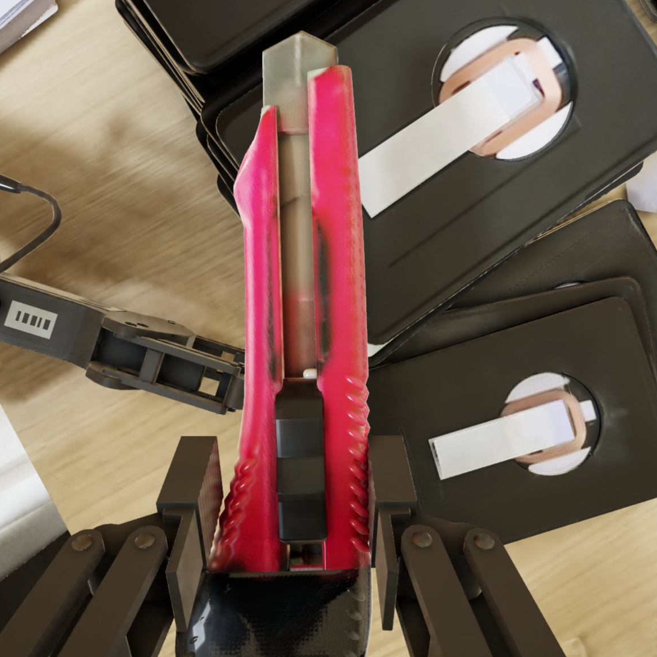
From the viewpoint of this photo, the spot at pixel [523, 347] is 257 mm away.
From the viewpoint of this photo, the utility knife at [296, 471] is 106 mm away.
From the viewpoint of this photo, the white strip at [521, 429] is 255 mm away.
